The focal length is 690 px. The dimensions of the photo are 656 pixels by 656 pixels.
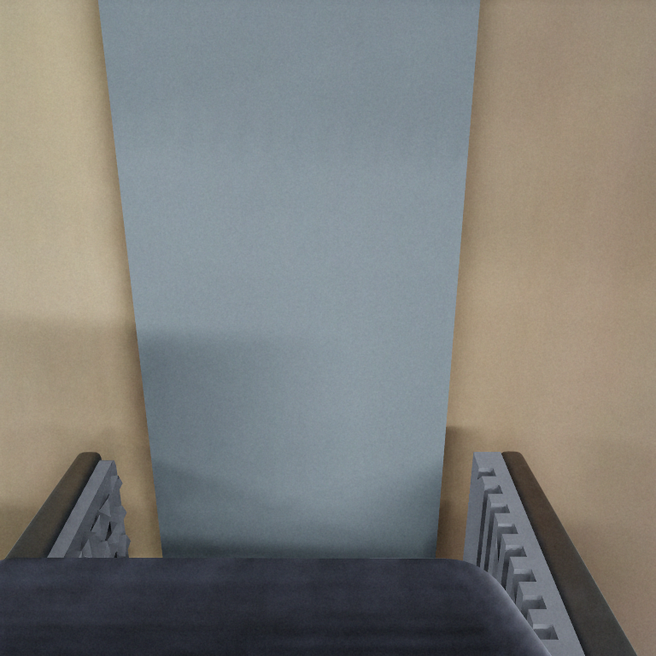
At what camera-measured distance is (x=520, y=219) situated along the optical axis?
0.341 ft

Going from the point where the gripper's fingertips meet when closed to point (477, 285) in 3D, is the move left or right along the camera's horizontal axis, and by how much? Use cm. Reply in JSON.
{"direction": "right", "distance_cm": 2.7}

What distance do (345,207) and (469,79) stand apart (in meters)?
0.021

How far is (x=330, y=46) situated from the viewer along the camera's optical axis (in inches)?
3.20

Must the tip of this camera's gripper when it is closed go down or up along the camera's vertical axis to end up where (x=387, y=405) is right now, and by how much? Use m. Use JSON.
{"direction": "up", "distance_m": 0.018}

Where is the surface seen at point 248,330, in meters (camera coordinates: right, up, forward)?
(-0.011, 0.000, 0.096)

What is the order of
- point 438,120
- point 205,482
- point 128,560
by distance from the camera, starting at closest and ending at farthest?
point 128,560 < point 438,120 < point 205,482

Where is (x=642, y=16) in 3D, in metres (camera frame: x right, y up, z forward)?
(0.043, 0.042, 0.093)

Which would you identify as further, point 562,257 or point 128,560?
point 562,257

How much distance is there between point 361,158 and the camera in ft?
0.283

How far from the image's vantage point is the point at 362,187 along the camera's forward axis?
0.288ft

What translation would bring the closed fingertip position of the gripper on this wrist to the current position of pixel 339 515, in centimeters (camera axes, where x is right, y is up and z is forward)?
(0.6, 0.0, 0.2)

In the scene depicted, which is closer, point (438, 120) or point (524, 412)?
point (438, 120)

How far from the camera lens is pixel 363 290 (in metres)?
0.093

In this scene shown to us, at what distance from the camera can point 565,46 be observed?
9.5cm

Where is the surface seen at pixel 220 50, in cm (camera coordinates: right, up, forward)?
(-1.3, 3.3, 8.1)

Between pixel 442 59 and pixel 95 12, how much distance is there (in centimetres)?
4.8

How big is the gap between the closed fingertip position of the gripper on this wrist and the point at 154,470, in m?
0.024

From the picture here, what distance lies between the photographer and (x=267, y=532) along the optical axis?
109 mm

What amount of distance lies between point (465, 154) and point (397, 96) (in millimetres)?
11

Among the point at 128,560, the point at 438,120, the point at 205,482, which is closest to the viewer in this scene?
the point at 128,560

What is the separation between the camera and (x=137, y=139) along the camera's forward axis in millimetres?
85

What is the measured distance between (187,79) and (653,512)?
0.107 meters

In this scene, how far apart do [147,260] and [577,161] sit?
0.207ft

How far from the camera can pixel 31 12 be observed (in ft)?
0.305
